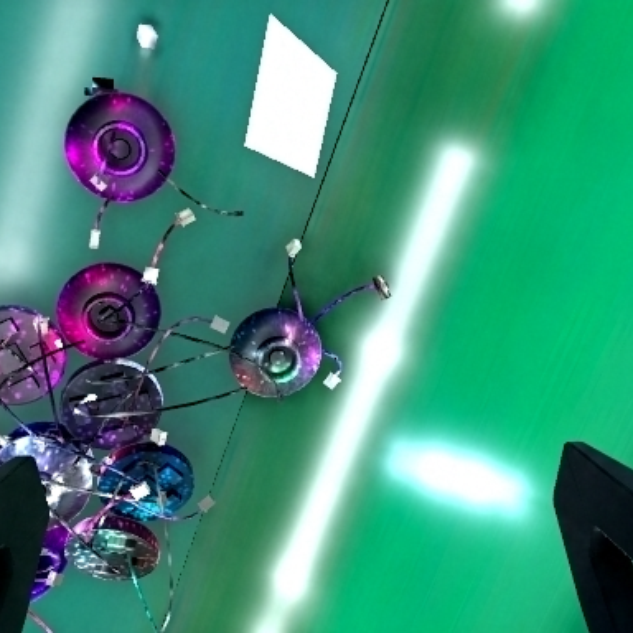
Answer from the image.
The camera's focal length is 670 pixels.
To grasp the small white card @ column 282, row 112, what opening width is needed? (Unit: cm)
Maybe 3 cm.

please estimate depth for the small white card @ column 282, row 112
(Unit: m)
0.28 m, roughly.

